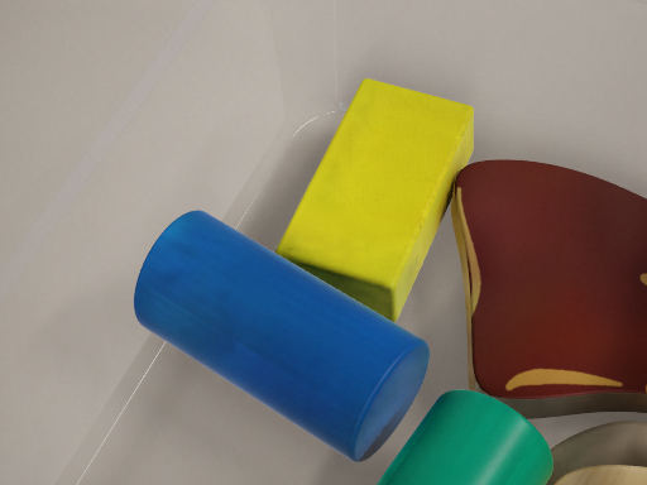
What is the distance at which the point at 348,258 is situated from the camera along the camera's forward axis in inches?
13.48

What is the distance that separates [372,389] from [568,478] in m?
0.046

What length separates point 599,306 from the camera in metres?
0.342

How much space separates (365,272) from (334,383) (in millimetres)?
38

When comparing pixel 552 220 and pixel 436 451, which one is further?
pixel 552 220

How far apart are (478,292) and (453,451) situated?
5.6 cm

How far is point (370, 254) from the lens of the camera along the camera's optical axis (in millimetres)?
343

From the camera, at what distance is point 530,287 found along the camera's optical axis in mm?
345

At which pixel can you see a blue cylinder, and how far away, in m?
[180, 289], 0.324 m

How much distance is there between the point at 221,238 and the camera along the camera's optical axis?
0.329 metres

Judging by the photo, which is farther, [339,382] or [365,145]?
[365,145]

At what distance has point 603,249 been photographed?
13.84 inches

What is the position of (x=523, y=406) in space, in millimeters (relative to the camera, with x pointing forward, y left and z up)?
(329, -43, -36)

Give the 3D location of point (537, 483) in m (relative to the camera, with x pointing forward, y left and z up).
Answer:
(0.305, -0.043, -0.048)

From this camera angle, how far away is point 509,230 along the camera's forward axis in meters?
0.354

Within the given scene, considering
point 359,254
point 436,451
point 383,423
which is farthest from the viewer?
point 359,254

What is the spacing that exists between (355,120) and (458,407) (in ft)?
0.295

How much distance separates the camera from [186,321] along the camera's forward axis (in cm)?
32.4
